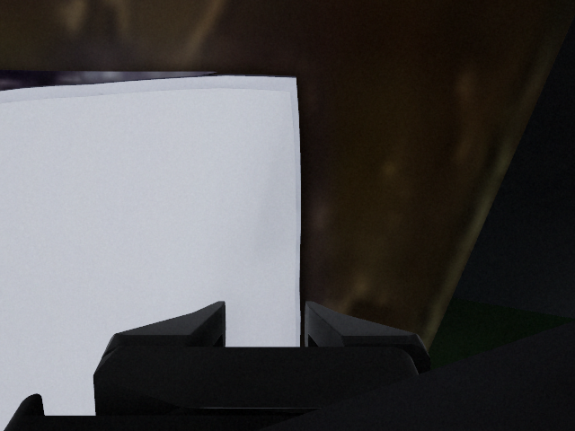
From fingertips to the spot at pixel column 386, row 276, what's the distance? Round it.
The spot at pixel column 386, row 276 is located 7 cm from the end effector's fingertips.
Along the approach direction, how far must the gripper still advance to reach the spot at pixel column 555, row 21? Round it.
The forward offset of the spot at pixel column 555, row 21 from the gripper's fingertips along the gripper's axis is 4 cm.
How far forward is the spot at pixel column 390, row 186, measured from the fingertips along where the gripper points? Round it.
Counting only the direction the gripper points, the spot at pixel column 390, row 186 is ahead of the jaw tips by 4 cm.
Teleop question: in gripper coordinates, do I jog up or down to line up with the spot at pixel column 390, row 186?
In gripper coordinates, the vertical direction toward the spot at pixel column 390, row 186 is up.
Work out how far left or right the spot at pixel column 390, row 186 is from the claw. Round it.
Centering the tool tip on the spot at pixel column 390, row 186 calls for a sideways translation of 5 cm right.
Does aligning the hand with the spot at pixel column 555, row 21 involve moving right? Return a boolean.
True
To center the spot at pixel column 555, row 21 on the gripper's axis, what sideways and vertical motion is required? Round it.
To center the spot at pixel column 555, row 21 on the tool axis, the gripper moves 11 cm right and 10 cm up.
